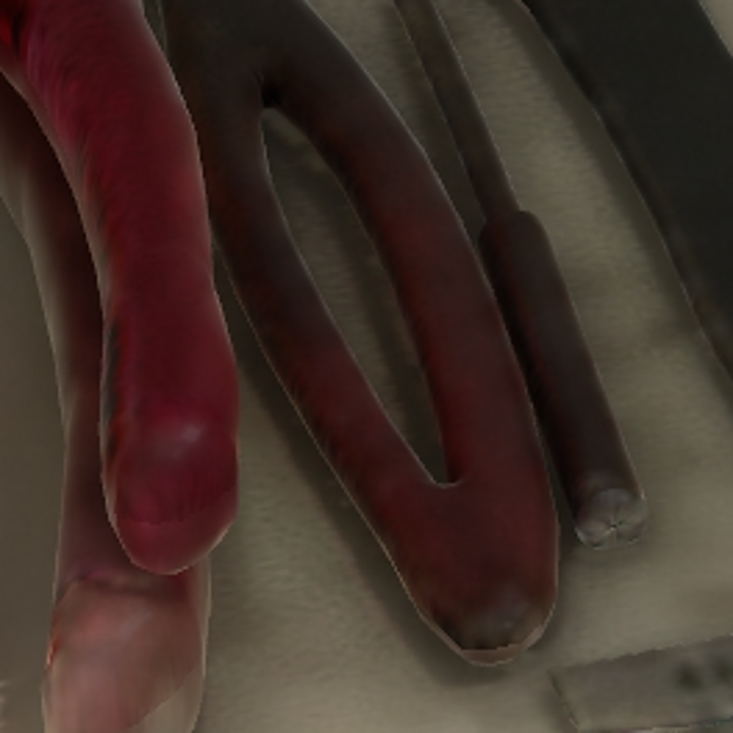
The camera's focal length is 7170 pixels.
Q: Give the depth of the point at 93,726 relative to the camera. (in millimeters) Reply in plain English.
A: The point at 93,726 sits about 750 mm away.
Q: If I drew a straight line from the point at 712,190 to the thin dark red screwdriver at 578,440, how long would it be? (in millimeters) Reply in plain English.
A: 56 mm or so.
Q: Give me the range from the camera to the dark red pliers at 220,56. (in millimeters) Reply in plain English.
A: Close to 861 mm.
